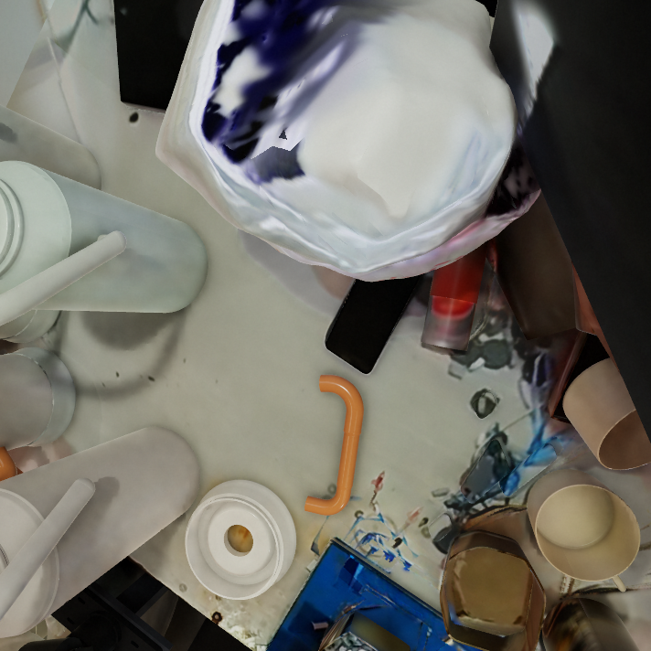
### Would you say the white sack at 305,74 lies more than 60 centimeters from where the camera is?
no

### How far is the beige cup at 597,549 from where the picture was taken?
The beige cup at 597,549 sits about 58.7 centimeters away.

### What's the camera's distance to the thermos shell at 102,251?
Roughly 46.4 centimeters from the viewpoint.

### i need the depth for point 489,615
It's 62.1 centimeters away.

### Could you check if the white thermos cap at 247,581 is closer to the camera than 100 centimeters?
yes

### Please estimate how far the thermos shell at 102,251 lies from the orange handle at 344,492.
Around 43.2 centimeters, point to point.

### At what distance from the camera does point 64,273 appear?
Looks like 42.2 centimeters.

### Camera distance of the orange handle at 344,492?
Looks like 65.6 centimeters.

